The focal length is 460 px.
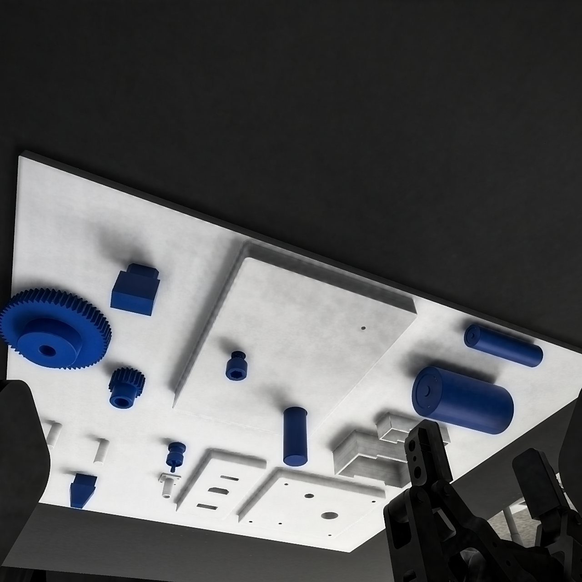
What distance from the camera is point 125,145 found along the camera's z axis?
21.4cm

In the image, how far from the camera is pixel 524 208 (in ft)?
0.781

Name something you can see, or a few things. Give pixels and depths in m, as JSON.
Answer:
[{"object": "thin blue cylinder", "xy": [514, 349], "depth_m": 0.283}, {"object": "large blue cylinder", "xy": [430, 393], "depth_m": 0.301}, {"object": "blue peg", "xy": [293, 449], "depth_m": 0.299}]

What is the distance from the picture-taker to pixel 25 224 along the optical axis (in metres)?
0.235

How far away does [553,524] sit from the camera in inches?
10.58

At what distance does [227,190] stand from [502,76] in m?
0.132

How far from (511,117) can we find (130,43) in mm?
165

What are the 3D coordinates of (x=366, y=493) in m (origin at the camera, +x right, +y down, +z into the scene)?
(0.070, 0.188, 0.429)

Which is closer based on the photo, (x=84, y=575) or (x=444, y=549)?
(x=444, y=549)

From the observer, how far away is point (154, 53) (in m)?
0.188

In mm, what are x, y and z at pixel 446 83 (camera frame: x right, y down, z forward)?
(66, -88, 196)

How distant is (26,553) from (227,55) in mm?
636

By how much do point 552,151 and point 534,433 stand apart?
0.860 ft

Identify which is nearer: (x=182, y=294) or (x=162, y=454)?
(x=182, y=294)

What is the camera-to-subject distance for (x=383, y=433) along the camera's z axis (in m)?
0.350

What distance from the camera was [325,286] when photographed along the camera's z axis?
0.247m

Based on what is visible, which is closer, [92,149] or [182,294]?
[92,149]

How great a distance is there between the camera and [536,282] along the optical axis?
272 mm
